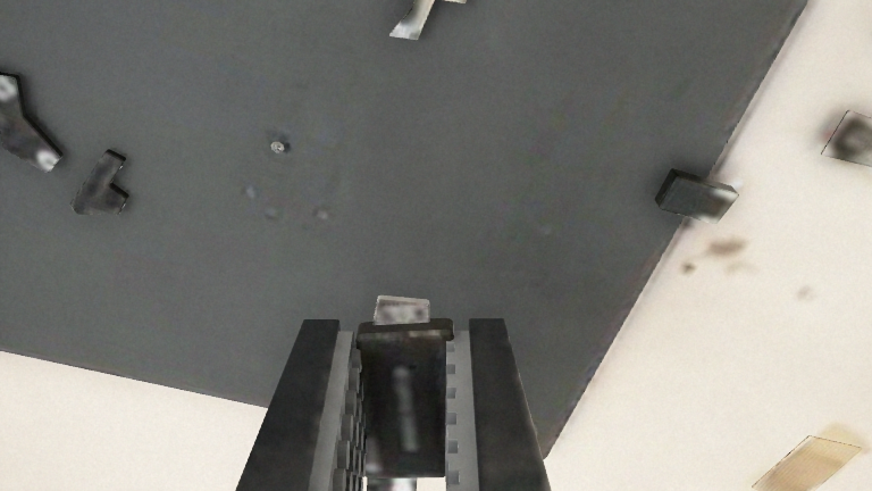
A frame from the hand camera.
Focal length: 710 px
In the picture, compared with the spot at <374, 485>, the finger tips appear higher.
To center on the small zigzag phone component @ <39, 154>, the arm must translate left.
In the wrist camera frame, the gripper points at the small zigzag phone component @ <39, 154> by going up.
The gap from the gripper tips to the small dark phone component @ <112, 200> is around 6.2 centimeters.
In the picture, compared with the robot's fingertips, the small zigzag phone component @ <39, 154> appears higher.
